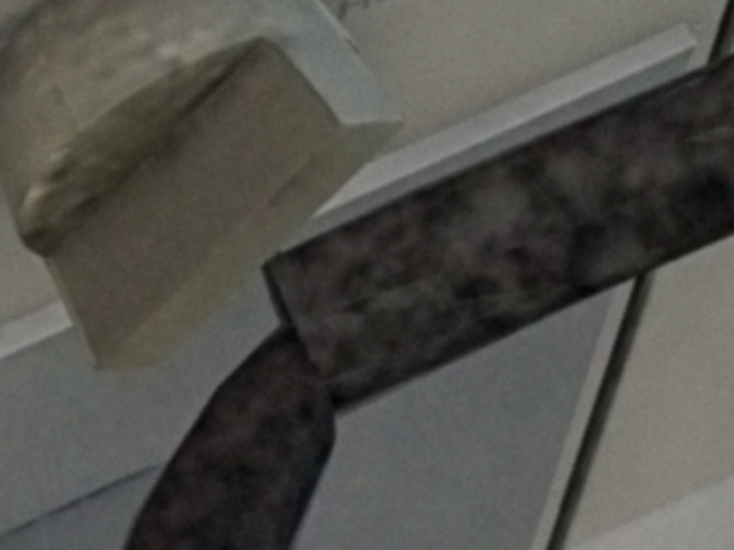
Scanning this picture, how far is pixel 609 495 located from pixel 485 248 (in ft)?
1.537

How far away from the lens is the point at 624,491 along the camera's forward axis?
0.765 metres

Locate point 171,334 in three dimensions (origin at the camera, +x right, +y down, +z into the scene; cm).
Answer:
(-2.0, 0.6, 54.2)

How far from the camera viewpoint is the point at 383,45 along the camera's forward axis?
57.9 centimetres

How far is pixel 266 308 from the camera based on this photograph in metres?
0.620

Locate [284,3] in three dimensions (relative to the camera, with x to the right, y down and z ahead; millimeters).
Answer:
(-8, -28, 529)

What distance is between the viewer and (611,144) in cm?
29.6

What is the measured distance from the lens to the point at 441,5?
0.578m

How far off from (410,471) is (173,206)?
0.559 ft

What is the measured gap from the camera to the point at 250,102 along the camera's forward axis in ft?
1.725

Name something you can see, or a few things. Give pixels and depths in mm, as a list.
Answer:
- stove knob [177, 149]: 532 mm

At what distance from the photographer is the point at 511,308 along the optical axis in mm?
298

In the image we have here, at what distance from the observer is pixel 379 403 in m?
0.669
